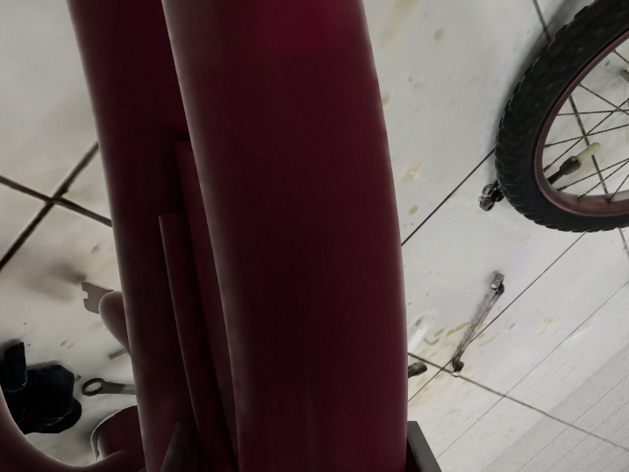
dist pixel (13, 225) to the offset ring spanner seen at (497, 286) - 71 cm
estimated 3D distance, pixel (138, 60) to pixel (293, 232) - 8 cm
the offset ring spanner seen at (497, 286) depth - 88 cm
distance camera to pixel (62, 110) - 36 cm
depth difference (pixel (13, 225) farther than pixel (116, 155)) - 26 cm
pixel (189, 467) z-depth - 12 cm
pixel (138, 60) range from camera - 14 cm
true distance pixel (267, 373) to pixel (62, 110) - 33 cm
